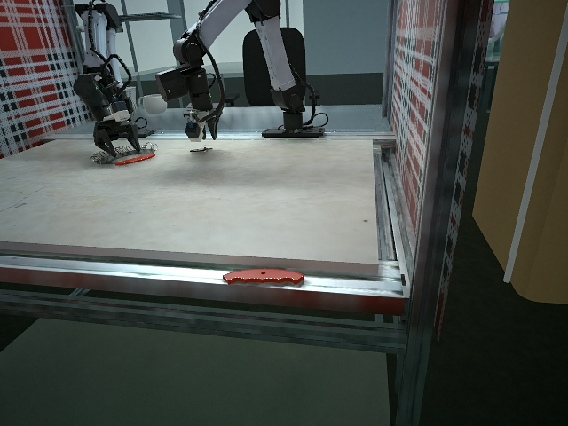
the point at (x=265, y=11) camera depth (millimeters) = 1006
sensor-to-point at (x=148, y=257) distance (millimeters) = 605
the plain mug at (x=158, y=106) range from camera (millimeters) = 1669
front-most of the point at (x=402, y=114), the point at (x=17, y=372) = point at (x=402, y=114)
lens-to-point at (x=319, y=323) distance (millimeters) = 560
